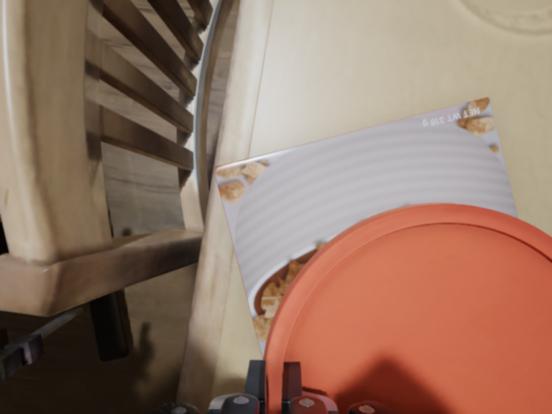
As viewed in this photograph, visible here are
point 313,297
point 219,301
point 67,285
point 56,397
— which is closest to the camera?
point 313,297

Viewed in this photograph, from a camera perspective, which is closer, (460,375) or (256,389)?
(256,389)

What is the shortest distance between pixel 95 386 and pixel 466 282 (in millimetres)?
1131

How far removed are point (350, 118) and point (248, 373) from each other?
0.219 m

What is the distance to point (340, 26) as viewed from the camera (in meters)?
0.324

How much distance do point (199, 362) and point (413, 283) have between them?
0.201 m

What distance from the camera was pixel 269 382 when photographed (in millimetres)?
180

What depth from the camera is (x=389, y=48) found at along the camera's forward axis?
1.070 feet

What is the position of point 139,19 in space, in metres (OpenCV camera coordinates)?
(-0.113, -0.156, 0.349)

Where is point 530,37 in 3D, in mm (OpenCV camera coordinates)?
(201, -134, 333)

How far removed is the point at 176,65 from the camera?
1.464ft

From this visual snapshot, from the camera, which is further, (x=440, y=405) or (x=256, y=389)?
(x=440, y=405)

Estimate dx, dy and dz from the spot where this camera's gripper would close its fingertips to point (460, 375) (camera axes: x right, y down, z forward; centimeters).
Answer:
(8.1, -0.4, 0.1)

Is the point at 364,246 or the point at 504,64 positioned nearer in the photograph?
the point at 364,246

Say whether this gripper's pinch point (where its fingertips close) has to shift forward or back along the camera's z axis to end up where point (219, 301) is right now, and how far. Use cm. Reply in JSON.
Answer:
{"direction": "forward", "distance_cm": 13.8}

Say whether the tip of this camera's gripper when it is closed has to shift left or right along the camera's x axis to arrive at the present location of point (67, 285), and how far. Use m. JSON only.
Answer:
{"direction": "left", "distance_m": 0.115}

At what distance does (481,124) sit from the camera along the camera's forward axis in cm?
28.2

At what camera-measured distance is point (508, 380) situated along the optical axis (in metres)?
0.183

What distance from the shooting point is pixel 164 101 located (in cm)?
42.2

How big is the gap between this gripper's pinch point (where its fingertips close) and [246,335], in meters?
0.143

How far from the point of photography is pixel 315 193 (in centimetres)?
27.7

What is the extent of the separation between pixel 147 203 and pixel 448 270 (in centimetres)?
98.6

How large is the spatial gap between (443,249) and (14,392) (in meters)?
1.234

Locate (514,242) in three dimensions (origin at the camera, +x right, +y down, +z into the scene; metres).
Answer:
(0.103, 0.015, 0.183)

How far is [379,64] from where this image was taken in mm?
326

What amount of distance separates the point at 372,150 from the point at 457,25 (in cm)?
14.0

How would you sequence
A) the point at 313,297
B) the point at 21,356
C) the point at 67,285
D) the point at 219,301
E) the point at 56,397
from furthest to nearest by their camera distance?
the point at 56,397, the point at 21,356, the point at 219,301, the point at 67,285, the point at 313,297
